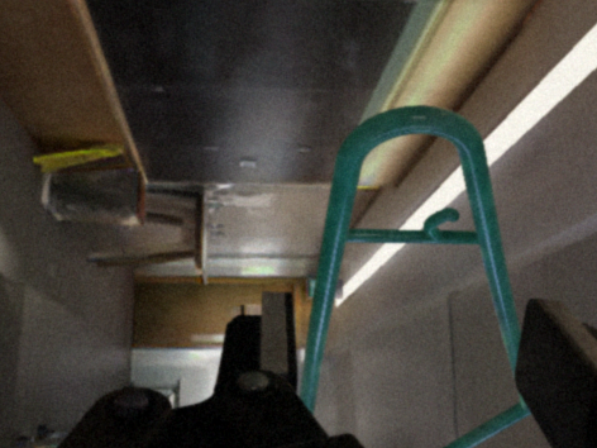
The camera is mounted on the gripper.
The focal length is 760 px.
1. Pixel 100,439 is less than 80 millimetres from camera, true?
Nope.
2. Pixel 507,299 is less than 500 millimetres from camera, true?
Yep.
3. Pixel 435,215 is less than 600 millimetres from camera, true?
Yep.
4. Pixel 545,314 is less than 350 millimetres from camera, true?
Yep.
5. Pixel 567,433 is less than 80 millimetres from camera, true?
Nope.
6. Pixel 313,437 is less than 250 millimetres from camera, true?
Yep.
7. Looking at this photo, what's the depth of pixel 550,339? [mm]
150 millimetres.
8. Estimate the real-world distance between pixel 550,339 and pixel 567,433. [mm]
18 millimetres.
